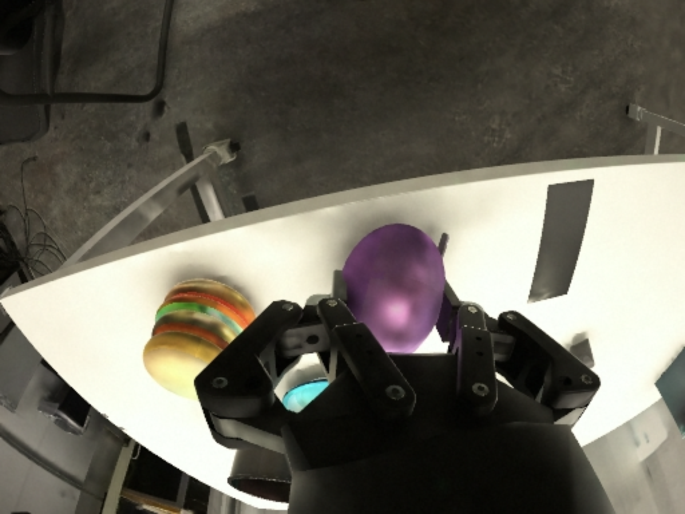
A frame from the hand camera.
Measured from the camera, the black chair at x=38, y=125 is 0.376 m away.
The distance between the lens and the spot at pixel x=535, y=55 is 0.704 m.
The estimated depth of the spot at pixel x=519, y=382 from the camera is 0.106 m.
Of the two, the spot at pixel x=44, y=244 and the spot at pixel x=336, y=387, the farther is the spot at pixel x=44, y=244.
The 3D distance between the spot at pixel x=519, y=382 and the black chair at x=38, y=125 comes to 0.885 m.
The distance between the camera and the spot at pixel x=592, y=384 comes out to 0.073 m.
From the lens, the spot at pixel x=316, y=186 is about 0.973 m away.
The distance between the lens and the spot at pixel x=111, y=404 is 0.319 m.
